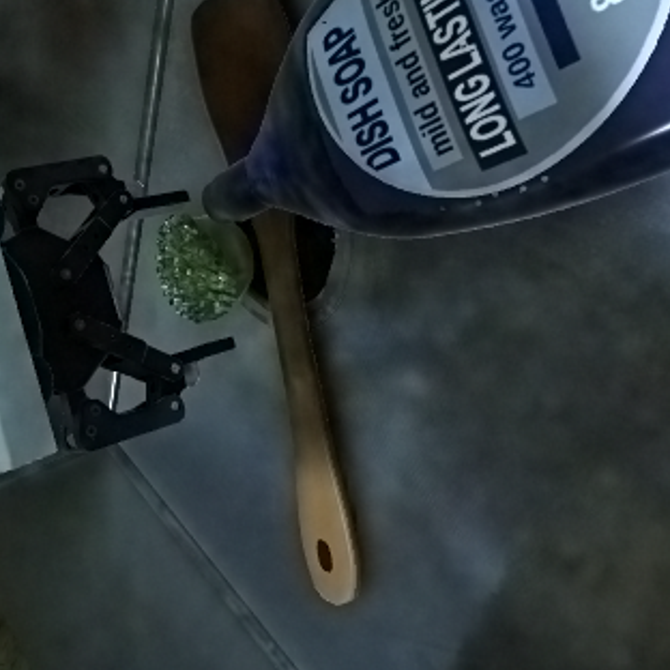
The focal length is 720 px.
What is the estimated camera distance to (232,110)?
37.4 cm

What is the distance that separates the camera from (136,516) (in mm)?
531

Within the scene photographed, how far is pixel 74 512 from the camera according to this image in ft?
1.692

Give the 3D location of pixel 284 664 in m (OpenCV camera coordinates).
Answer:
(-0.040, 0.203, 0.481)

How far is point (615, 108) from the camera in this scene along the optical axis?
0.665 feet

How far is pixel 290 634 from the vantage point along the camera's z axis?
18.59 inches

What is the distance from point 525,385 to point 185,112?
0.791 ft

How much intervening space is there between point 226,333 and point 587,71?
0.939ft

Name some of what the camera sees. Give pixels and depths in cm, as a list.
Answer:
- green round scrubber (196,248): 38.5 cm
- wooden cooking utensil (310,432): 39.9 cm

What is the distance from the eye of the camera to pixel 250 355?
0.433 meters

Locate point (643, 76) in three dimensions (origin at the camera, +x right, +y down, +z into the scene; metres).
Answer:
(0.076, -0.068, 0.195)

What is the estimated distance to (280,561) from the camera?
0.462 m

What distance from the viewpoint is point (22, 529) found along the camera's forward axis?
1.610 ft
